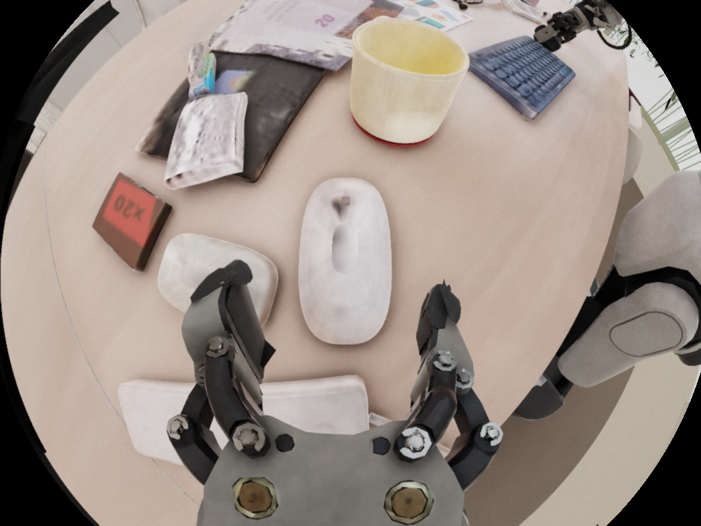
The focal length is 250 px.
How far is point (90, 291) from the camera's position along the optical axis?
0.190 metres

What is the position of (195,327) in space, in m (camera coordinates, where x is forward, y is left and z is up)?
(0.075, 0.054, -0.022)

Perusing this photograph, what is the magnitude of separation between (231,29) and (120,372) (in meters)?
0.468

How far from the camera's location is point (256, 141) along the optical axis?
0.205m

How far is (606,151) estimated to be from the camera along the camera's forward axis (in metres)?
0.234

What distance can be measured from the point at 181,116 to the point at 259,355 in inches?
9.51

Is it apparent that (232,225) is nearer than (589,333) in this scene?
Yes

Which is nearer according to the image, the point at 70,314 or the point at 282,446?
the point at 282,446

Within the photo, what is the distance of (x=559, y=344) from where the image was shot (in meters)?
0.190

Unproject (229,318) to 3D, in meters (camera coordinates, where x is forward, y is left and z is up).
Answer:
(0.084, 0.044, -0.020)

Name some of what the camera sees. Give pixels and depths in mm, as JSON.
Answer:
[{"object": "cream mug", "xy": [404, 91], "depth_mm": 146}, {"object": "white computer mouse", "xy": [357, 307], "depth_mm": 164}, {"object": "blue keyboard", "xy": [513, 78], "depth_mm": 224}]

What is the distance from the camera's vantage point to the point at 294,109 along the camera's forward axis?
0.691 ft

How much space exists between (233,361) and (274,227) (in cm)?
14.5

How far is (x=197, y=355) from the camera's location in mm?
79

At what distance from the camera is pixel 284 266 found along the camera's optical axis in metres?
0.198

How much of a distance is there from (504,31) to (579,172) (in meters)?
0.326

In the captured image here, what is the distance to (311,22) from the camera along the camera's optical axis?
231mm

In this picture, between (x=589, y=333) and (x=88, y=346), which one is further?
(x=589, y=333)
